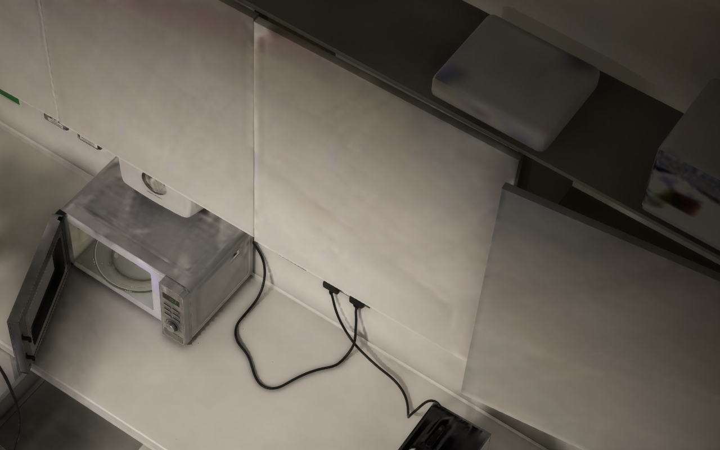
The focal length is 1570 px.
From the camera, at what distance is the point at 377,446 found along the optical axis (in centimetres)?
406.8

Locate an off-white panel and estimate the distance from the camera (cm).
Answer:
(350,175), 324.6 cm

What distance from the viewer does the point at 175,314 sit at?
161.35 inches

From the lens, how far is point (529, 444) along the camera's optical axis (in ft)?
13.448

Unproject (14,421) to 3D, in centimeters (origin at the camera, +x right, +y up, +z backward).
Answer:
(-94.0, -53.4, -427.5)

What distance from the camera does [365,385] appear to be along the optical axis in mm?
4177

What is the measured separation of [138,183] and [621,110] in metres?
1.583

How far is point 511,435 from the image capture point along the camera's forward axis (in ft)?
13.488

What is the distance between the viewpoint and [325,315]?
4.292 meters

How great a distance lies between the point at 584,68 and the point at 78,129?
138.6 cm

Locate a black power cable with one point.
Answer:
(346, 355)

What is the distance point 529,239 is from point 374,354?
1.382 metres

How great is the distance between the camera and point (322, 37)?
3042mm

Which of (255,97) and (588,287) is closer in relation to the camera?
(588,287)

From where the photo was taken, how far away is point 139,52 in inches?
134.13

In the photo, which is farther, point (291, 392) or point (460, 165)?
point (291, 392)

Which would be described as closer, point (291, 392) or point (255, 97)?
point (255, 97)

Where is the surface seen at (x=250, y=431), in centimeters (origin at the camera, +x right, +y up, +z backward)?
(-28.5, -53.5, -407.4)

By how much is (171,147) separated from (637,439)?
1.234m
